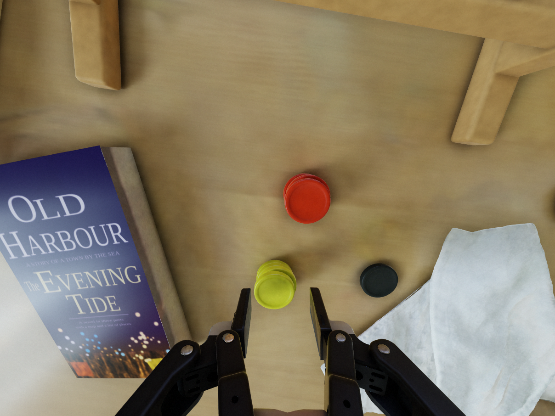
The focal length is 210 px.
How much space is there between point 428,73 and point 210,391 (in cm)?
34.4

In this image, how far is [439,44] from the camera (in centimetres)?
14.2

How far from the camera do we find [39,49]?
0.437ft

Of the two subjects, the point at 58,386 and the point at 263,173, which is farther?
the point at 58,386

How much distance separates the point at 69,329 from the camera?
16.1cm

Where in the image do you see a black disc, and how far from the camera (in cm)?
[373,278], 18.1 cm

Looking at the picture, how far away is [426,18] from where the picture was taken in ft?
0.32

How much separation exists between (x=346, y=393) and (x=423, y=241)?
0.15 metres

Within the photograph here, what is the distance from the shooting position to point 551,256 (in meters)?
0.19

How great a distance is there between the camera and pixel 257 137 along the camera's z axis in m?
0.15

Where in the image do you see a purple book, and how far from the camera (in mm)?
(104,300), 152 mm

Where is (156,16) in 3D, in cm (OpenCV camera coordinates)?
(-7.9, -12.5, 13.2)

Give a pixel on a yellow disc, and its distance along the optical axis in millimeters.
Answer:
[279,283], 159 millimeters

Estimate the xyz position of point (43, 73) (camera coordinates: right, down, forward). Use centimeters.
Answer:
(-16.1, -9.3, 13.7)

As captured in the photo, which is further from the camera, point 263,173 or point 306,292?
point 306,292

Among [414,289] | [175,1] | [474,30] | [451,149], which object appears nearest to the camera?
[474,30]

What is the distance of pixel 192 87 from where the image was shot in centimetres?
14.3

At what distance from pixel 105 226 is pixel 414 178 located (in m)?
0.23

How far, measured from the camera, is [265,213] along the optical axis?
0.17 metres

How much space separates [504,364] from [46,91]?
16.23 inches
